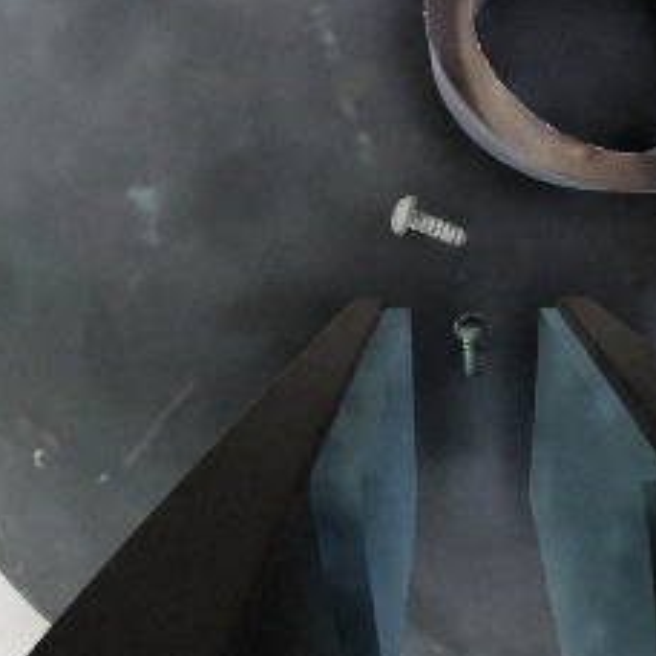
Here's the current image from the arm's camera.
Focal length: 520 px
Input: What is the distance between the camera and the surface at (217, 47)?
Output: Roughly 6.6 cm.
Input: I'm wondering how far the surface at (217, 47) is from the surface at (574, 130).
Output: Close to 5.1 cm.
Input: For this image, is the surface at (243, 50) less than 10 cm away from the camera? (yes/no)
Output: Yes.
